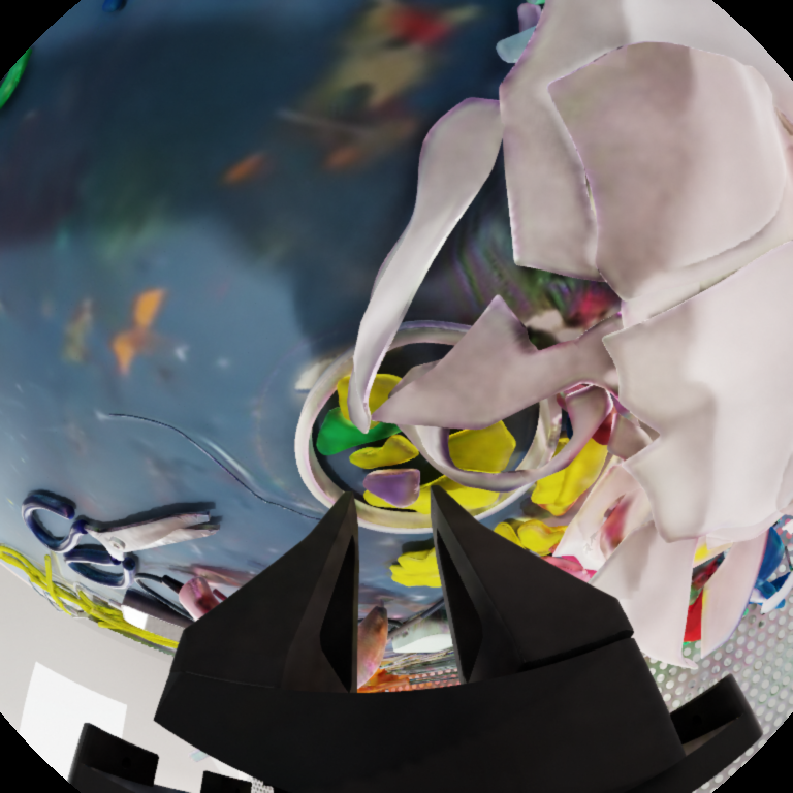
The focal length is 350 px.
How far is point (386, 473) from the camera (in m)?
0.11
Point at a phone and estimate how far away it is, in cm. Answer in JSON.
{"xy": [175, 625], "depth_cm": 20.4}
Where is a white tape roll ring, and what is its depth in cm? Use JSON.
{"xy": [304, 440], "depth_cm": 10.6}
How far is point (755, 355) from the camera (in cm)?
4.1
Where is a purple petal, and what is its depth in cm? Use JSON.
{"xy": [403, 482], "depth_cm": 11.1}
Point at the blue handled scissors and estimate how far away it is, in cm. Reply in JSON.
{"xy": [172, 532], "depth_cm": 13.9}
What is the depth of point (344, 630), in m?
0.08
